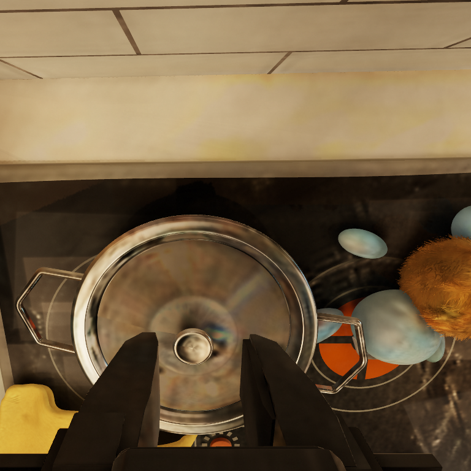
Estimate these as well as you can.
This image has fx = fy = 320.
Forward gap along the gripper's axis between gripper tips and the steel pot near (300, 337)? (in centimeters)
Estimated 2.2 centimeters.
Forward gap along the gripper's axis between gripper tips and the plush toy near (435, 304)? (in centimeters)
Estimated 2.3 centimeters.
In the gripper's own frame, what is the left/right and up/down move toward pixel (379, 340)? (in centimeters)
To center pixel (379, 340) on the tool axis, the gripper moves 7.8 centimeters right and 1.1 centimeters down.
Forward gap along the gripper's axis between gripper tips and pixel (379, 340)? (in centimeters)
Estimated 2.7 centimeters.
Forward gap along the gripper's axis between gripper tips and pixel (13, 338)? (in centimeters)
Estimated 5.5 centimeters.
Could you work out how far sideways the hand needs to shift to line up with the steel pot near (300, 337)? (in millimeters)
Around 42 millimeters right.
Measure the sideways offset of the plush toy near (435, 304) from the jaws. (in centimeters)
Just about 9.6 centimeters right.
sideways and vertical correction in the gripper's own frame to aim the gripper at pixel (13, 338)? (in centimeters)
Move the gripper 9.7 centimeters left and 3.0 centimeters down.
